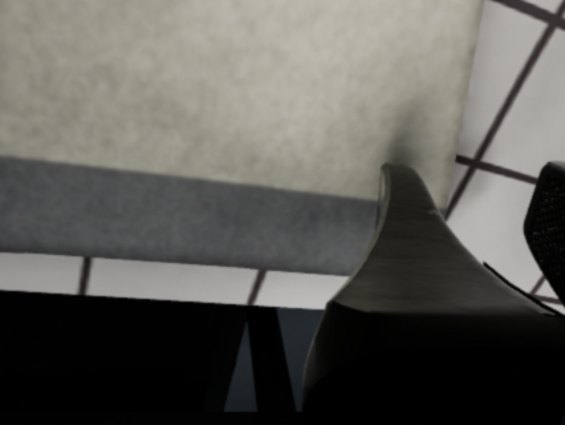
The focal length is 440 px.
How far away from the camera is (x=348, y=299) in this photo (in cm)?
4.8

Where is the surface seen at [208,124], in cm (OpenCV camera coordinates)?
(-1.7, -2.1, 10.1)

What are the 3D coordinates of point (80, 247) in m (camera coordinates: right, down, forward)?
(-0.051, 0.009, 0.113)

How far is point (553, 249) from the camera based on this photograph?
10.2cm

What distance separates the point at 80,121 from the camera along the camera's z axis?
9.7cm

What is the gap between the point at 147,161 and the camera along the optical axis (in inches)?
4.09

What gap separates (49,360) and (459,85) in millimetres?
467

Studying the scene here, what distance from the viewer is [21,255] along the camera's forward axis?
0.118 m

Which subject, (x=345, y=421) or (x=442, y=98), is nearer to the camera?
(x=345, y=421)

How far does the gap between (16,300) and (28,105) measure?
1.585 feet

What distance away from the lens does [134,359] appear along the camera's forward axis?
46.7 centimetres

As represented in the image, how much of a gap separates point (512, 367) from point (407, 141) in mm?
80

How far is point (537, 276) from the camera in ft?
0.502

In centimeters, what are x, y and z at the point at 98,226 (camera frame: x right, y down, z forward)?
(-4.6, 0.3, 11.1)

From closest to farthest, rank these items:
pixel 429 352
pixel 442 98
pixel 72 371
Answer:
1. pixel 429 352
2. pixel 442 98
3. pixel 72 371

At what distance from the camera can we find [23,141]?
0.318 ft

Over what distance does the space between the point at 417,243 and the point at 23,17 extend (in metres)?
0.084

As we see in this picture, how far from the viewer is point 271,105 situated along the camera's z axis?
0.101 meters

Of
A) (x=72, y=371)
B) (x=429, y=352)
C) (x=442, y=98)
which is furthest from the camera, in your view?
(x=72, y=371)

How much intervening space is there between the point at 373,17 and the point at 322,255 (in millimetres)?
64
